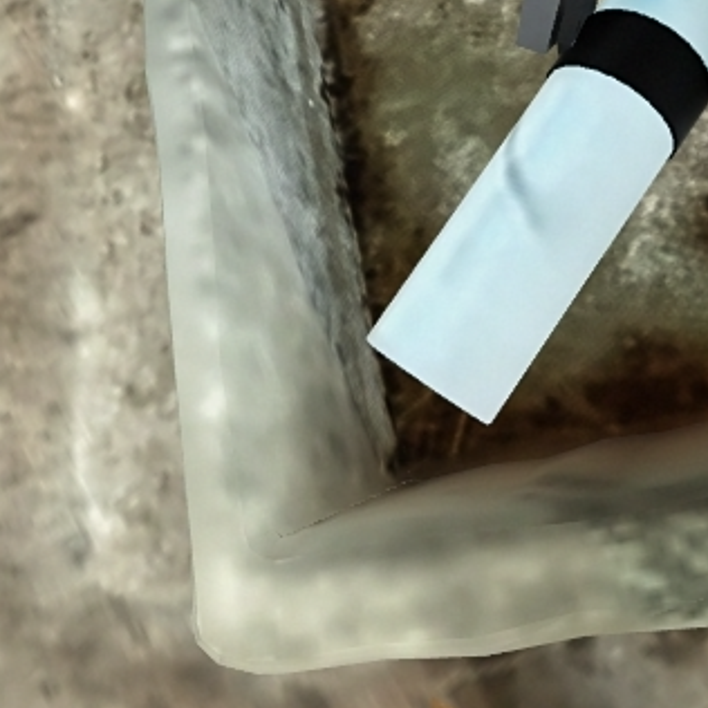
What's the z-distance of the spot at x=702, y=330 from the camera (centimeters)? approx. 12.3 cm
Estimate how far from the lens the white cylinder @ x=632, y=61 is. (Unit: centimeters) approx. 6.9 cm
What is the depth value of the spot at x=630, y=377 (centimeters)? approx. 12.7 cm
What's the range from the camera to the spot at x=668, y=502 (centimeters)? approx. 7.6 cm
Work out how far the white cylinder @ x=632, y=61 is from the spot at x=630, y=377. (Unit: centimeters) approx. 7.4 cm
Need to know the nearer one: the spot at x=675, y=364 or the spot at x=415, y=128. the spot at x=675, y=364
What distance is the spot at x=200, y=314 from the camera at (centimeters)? approx. 10.1 cm
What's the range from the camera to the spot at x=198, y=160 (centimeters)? approx. 10.6 cm
